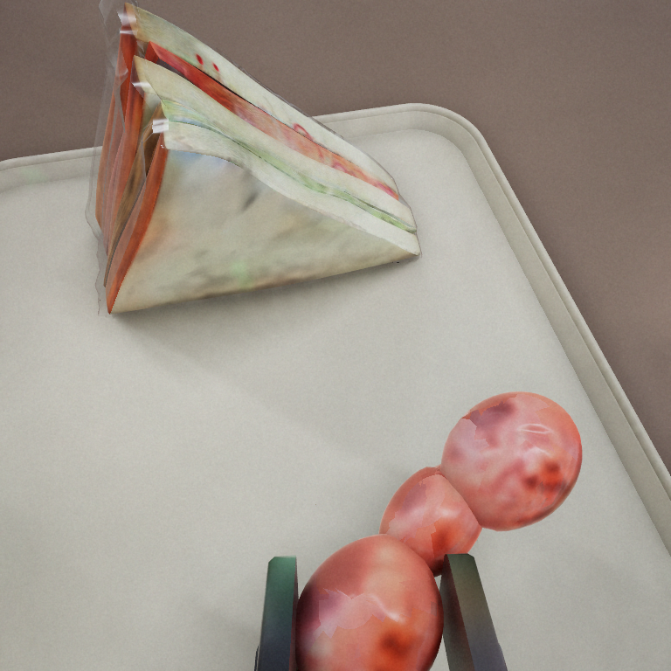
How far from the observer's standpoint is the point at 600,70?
0.323 metres

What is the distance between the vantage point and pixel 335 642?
4.11 inches

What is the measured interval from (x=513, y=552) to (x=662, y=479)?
65 mm

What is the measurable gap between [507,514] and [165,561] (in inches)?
4.78

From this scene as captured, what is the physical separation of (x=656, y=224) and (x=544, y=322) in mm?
101

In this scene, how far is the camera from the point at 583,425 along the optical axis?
209 millimetres

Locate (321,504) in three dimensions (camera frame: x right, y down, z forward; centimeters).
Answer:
(-0.5, 6.4, 18.7)

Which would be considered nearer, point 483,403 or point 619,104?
point 483,403

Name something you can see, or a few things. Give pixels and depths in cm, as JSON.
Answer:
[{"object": "sandwich", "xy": [231, 183], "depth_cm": 14.8}, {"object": "meat skewer", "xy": [511, 449], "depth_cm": 12.2}]

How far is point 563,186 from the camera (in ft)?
0.902

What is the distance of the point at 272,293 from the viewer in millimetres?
226

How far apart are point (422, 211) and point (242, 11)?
195mm

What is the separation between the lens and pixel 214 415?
0.654ft

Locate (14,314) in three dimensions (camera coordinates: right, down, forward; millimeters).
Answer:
(-138, -9, 212)

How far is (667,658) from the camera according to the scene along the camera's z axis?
173 millimetres

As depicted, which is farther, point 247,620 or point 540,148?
point 540,148

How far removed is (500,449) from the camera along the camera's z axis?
12.3 cm

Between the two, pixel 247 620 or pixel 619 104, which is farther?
pixel 619 104
